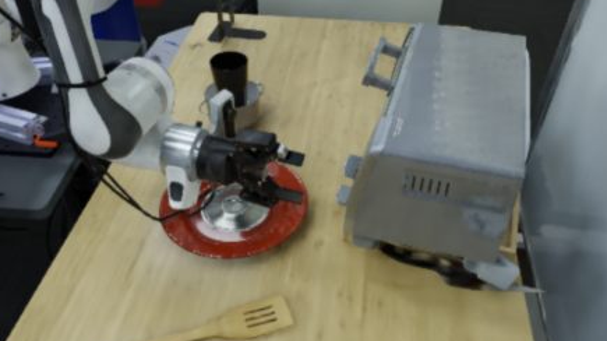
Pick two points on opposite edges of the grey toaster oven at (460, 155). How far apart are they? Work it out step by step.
True size: about 20.1 cm
Edges: (367, 143), (524, 164)
Size in the image = sqrt((524 - 367)^2 + (164 - 143)^2) = 158 px
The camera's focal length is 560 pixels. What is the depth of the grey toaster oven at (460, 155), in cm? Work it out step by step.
Distance = focal length * true size / size in the image = 560 * 20.1 / 158 = 71.2 cm
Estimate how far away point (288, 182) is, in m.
1.02
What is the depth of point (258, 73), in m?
1.33
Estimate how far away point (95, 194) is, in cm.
102.0
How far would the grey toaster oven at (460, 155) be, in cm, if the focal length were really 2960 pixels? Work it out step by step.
Distance = focal length * true size / size in the image = 2960 * 20.1 / 158 = 376.6 cm
